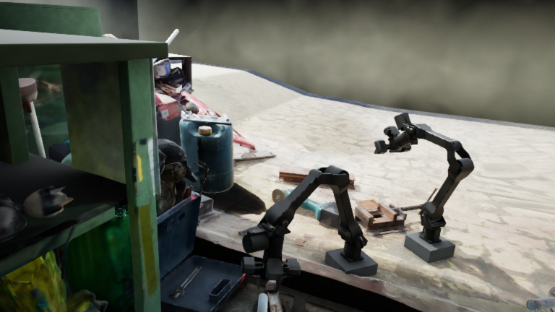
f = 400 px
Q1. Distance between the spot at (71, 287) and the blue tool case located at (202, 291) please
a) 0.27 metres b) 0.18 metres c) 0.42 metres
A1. c

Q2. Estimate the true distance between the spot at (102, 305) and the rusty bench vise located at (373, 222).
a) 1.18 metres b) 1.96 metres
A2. a

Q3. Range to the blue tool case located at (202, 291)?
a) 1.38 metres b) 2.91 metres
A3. a

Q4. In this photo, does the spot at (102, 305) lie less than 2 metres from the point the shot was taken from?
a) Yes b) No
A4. a

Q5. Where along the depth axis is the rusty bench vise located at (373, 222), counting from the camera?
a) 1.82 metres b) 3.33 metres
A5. a

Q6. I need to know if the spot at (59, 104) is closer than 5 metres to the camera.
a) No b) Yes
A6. b

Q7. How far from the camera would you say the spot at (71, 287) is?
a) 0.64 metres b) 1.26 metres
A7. b

